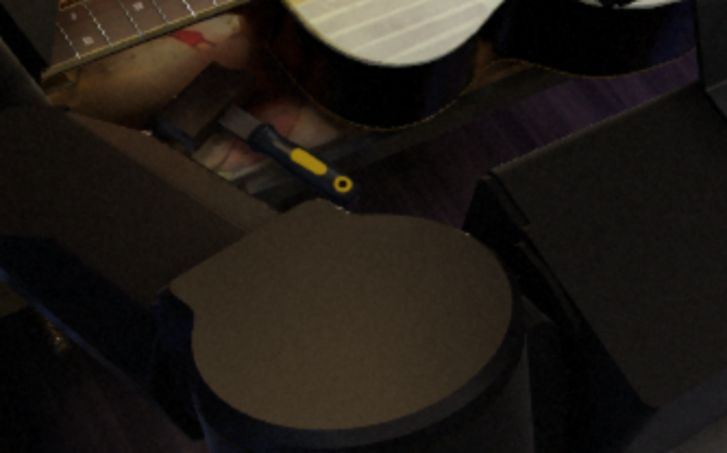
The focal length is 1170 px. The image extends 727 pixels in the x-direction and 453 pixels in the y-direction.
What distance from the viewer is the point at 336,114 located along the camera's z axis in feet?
3.41

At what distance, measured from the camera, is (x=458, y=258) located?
16.95 inches

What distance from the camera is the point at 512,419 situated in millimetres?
405

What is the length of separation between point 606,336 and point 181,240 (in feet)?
0.60

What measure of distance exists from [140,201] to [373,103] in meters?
0.51

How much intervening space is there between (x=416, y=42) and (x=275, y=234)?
54.2 cm

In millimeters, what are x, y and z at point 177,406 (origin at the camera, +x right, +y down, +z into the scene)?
(-74, 73, 488)

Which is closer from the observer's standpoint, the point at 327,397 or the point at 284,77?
the point at 327,397

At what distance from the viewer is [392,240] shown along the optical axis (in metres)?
0.44

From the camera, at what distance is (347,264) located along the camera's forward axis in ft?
1.43

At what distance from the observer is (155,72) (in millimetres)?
1061

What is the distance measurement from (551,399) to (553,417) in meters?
0.01

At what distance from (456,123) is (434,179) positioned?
1.00 meters

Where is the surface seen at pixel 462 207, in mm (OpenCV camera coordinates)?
(176, -33, 2079)

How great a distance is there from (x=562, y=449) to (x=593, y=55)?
674 mm

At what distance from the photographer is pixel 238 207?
1.654ft

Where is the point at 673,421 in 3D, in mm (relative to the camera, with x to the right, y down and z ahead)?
(120, 76, 444)

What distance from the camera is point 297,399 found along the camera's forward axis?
1.262 feet

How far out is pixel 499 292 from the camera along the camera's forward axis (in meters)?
0.41
